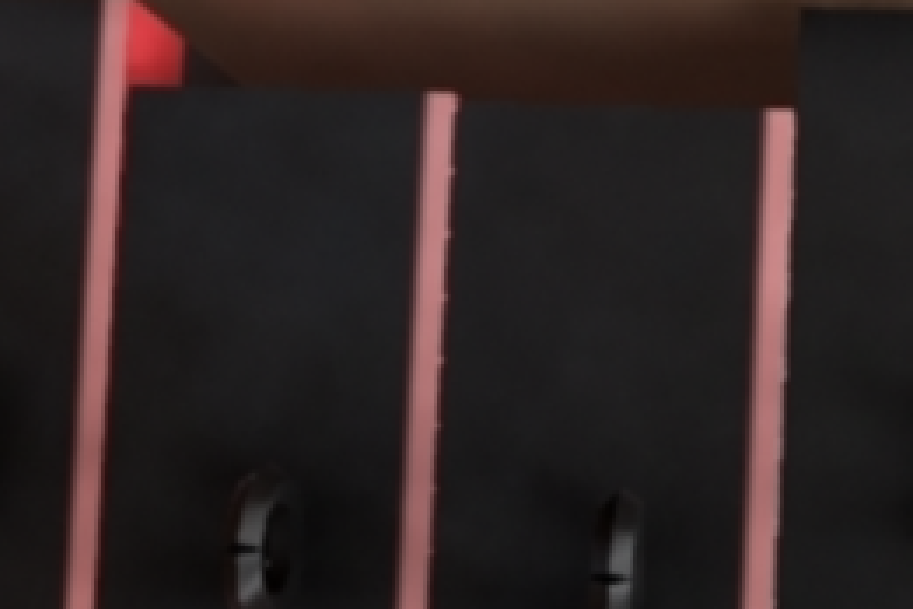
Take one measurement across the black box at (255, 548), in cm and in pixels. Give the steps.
Real size: about 2.8 cm
Edges: (101, 539), (429, 560)
Size in pixels = sqrt((429 - 101)^2 + (560 - 539)^2) = 329 px
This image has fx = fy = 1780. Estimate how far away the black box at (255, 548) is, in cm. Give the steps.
Distance from the camera = focal length * real size / size in pixels = 1780 * 2.8 / 329 = 15.1 cm
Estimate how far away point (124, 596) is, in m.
0.147
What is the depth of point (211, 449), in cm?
14.7
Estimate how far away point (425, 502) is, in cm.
14.5
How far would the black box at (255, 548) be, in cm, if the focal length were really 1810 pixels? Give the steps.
Distance from the camera = focal length * real size / size in pixels = 1810 * 2.8 / 329 = 15.4 cm
